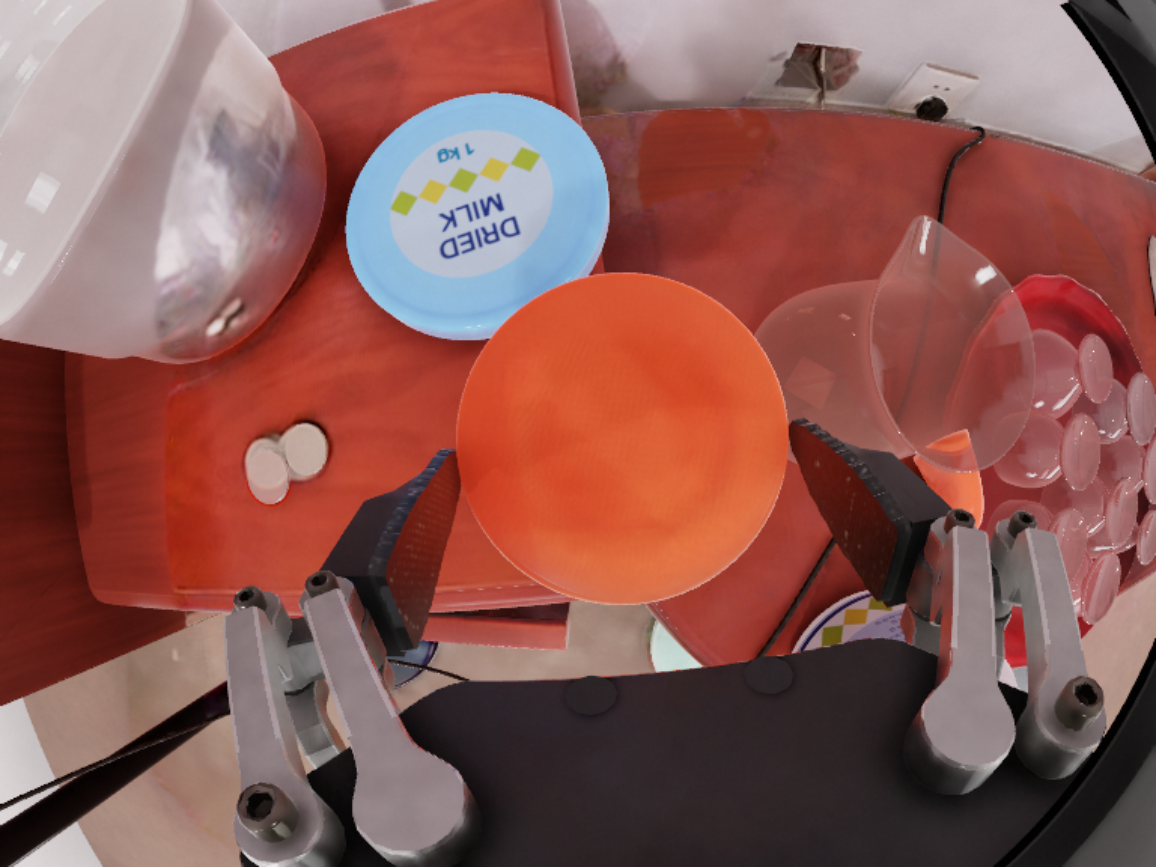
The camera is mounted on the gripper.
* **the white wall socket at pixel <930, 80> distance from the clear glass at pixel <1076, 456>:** 39.5 cm
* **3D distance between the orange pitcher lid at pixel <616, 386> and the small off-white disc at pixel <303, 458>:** 16.3 cm
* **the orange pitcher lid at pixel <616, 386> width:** 8.6 cm
